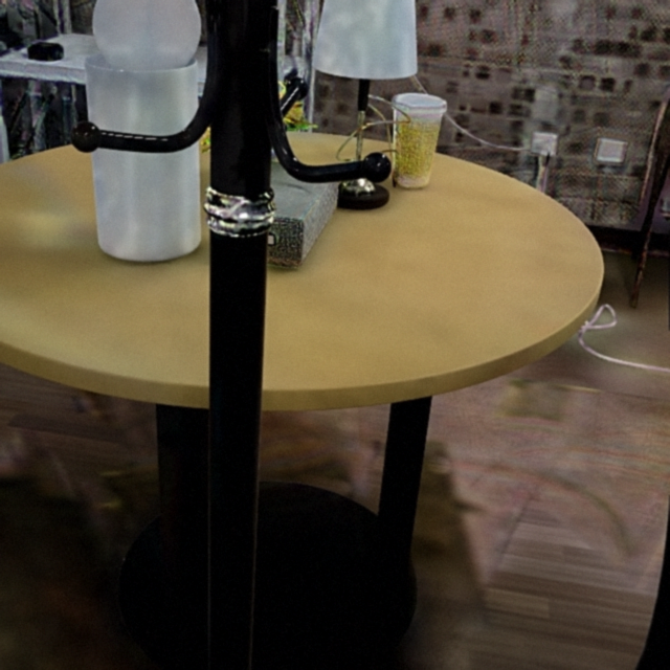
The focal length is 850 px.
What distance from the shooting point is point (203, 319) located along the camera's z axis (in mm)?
1027

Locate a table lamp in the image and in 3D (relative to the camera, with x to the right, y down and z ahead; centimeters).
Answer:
(370, 46), at (5.2, -42.4, 125.4)

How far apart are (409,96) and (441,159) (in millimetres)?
231

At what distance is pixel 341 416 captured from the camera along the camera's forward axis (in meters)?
2.253

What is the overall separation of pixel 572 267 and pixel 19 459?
1383 mm

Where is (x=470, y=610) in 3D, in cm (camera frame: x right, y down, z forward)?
(26.6, 54.2, 167.6)

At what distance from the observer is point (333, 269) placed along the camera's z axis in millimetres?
1180

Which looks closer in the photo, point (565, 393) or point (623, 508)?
point (623, 508)

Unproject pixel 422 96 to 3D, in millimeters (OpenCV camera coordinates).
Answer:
(151, -413, 1478)

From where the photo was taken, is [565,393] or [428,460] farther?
[565,393]

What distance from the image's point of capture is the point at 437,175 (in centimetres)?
158.8

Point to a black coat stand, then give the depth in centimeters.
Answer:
(239, 58), 58.1 centimeters

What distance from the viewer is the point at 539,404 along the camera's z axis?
7.776ft

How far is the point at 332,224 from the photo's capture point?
4.373 feet

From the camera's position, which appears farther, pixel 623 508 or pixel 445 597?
pixel 623 508

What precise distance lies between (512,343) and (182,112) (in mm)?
509

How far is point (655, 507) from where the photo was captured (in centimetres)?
200.3

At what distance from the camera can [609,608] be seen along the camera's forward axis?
1706mm

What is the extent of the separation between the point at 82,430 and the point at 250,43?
169.8cm
